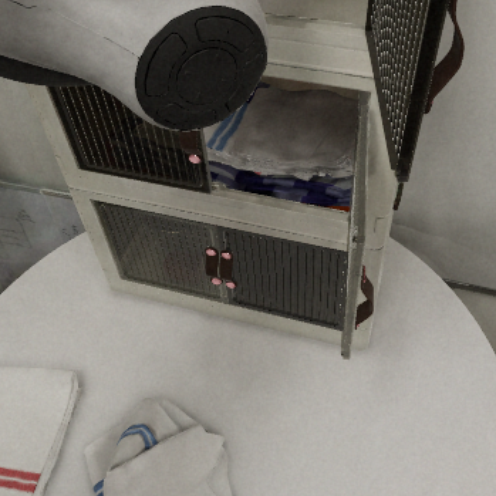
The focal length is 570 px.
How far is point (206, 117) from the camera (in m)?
0.293
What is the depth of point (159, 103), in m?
0.274
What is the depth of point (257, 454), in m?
0.829
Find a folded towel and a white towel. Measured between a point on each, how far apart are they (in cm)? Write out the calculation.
Folded towel: at (304, 176), depth ~ 76.2 cm
White towel: at (179, 452), depth ~ 79.6 cm
Difference in the image plane ~ 41.9 cm
Depth difference = 79.6 - 76.2 = 3.4 cm
Distance = sqrt(difference in the image plane**2 + depth difference**2) = sqrt(41.9**2 + 3.4**2) = 42.0 cm
